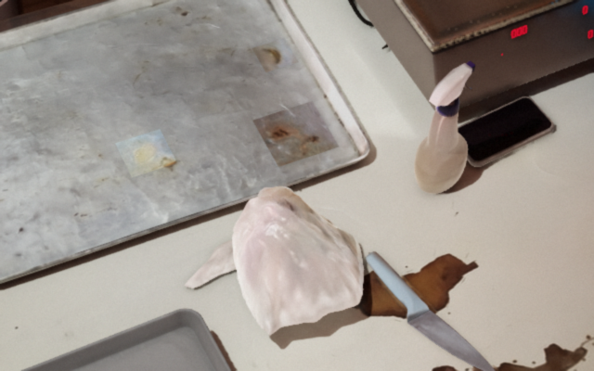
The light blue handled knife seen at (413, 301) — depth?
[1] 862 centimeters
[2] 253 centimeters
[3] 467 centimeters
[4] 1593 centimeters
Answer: [2] 253 centimeters
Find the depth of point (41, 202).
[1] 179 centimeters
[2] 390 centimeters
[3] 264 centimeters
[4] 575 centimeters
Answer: [3] 264 centimeters
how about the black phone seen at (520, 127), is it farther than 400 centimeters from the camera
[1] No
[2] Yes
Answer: [1] No
